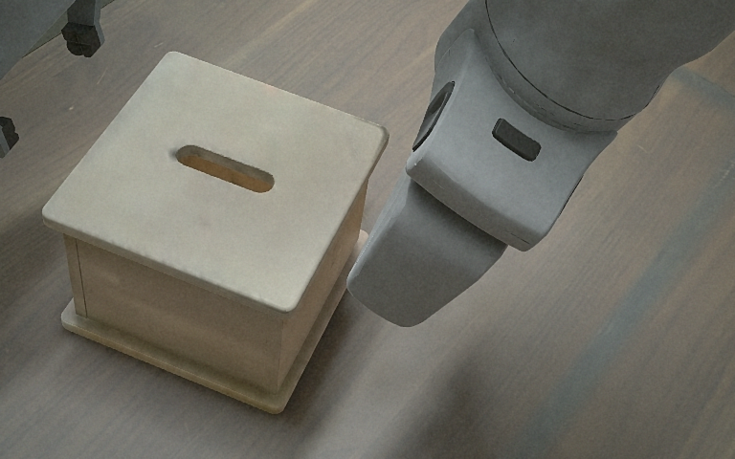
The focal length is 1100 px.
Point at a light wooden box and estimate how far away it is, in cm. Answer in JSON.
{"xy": [272, 298], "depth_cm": 57.3}
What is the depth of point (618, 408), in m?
0.686
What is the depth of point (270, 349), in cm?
61.8
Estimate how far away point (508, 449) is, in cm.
65.9
